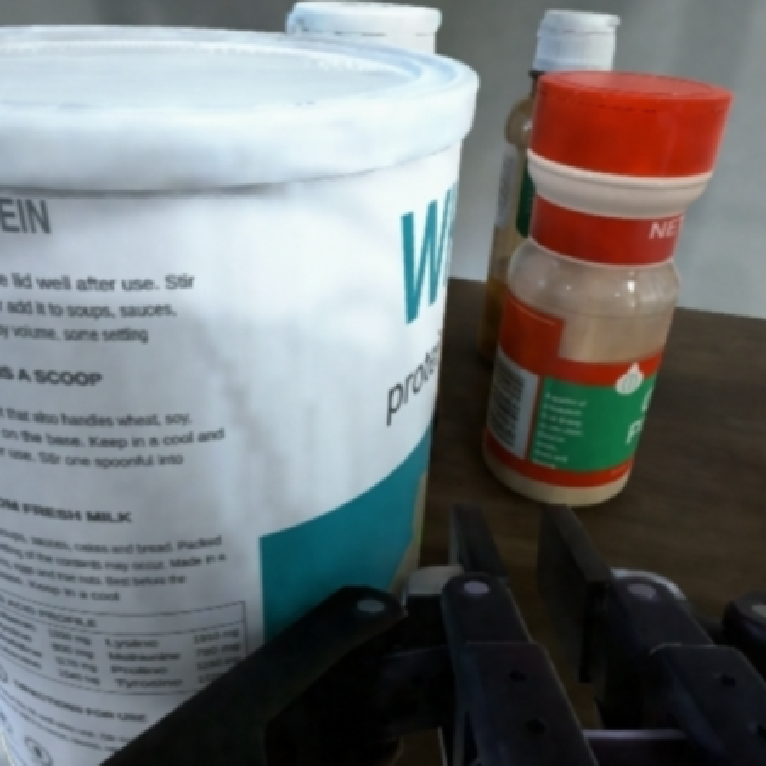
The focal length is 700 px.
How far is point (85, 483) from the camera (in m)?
0.094
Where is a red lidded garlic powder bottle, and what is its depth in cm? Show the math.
Pixel: (571, 423)
Edge pixels: (502, 317), (665, 342)
Span in the image = √((665 - 502)² + (342 - 317)²) = 165 px
True span ≈ 4.9 cm
Depth = focal length × true span / span in the image = 700 × 4.9 / 165 = 20.8 cm
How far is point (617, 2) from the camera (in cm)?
42.0
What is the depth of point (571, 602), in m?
0.137
